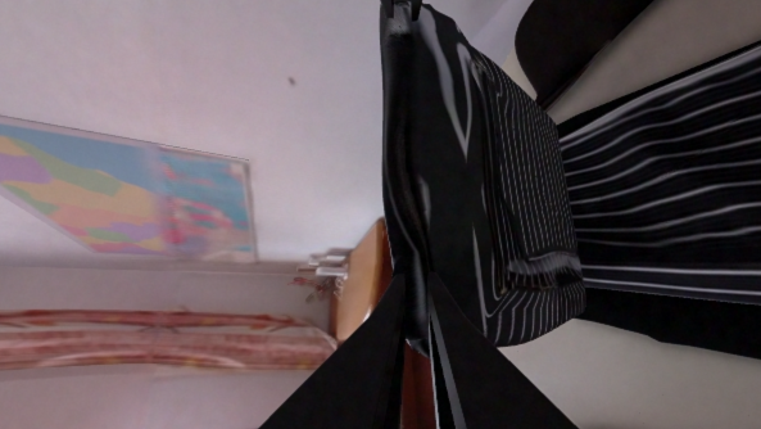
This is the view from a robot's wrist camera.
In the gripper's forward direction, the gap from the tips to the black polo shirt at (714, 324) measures 73 millimeters.
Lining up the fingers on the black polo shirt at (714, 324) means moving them 231 millimeters right and 99 millimeters down.
